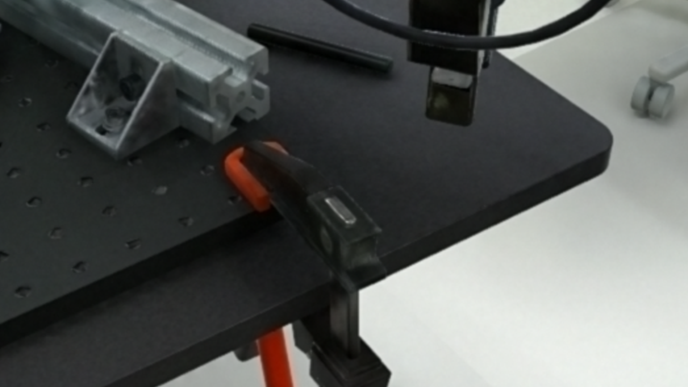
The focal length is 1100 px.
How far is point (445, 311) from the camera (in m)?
1.486
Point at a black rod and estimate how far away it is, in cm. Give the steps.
Pixel: (272, 34)
Opposite edges: (247, 29), (393, 67)
Apparent size = √((393 - 247)² + (67 - 29)²) = 151 px
Real size ≈ 8.9 cm
Depth = focal length · real size / apparent size = 1100 · 8.9 / 151 = 64.8 cm
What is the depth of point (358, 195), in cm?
52.5
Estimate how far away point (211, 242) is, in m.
0.488
